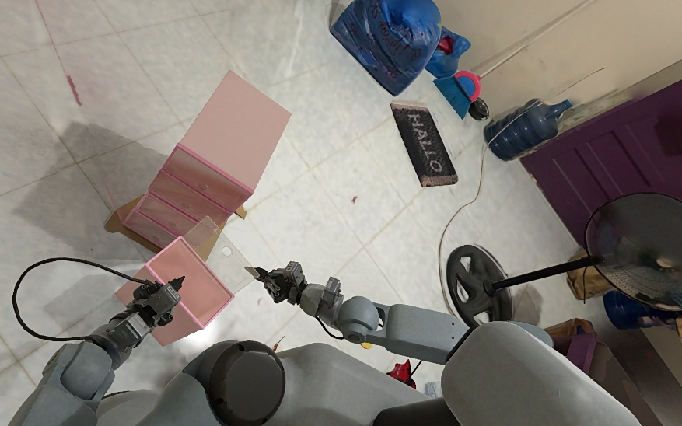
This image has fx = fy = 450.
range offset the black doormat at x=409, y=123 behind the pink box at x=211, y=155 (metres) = 1.417
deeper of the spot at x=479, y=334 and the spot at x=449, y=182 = spot at x=449, y=182
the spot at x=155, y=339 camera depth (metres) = 1.218
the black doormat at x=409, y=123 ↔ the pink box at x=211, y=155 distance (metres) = 1.602
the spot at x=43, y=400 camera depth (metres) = 0.566
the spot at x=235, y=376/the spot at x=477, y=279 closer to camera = spot at x=235, y=376
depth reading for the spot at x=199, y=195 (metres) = 1.078
